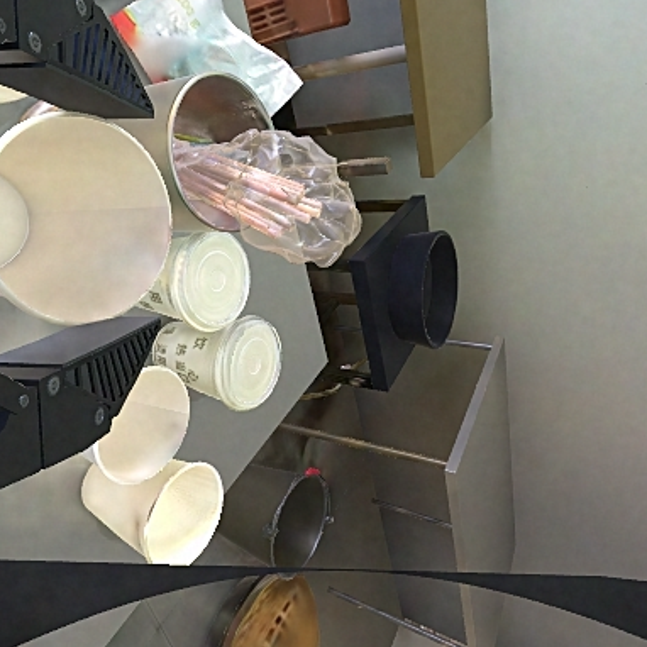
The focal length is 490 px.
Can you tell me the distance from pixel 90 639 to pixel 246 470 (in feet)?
4.352

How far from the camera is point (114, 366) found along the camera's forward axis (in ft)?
0.536

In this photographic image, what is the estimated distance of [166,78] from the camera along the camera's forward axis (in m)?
0.420

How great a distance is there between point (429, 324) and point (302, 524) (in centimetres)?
84.0

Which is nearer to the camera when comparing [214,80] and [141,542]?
[214,80]

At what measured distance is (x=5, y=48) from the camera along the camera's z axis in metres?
0.107

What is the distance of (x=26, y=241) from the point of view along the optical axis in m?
0.248

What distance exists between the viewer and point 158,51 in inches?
15.91

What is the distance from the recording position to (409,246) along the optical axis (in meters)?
1.445

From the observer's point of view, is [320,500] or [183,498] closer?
[183,498]

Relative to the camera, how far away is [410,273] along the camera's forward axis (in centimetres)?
139.6

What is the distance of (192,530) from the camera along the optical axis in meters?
0.427

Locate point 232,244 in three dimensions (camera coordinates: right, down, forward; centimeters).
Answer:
(-7.5, -6.7, 39.4)

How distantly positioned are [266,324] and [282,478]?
1.329 metres

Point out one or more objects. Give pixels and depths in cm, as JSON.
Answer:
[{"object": "golden-brown dome", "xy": [270, 632], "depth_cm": 179.8}, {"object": "pink straws", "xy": [304, 205], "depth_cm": 26.7}]

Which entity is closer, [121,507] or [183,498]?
[121,507]

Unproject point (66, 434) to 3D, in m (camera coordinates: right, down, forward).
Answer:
(-0.072, 0.030, 0.138)

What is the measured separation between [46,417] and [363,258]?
1210 mm
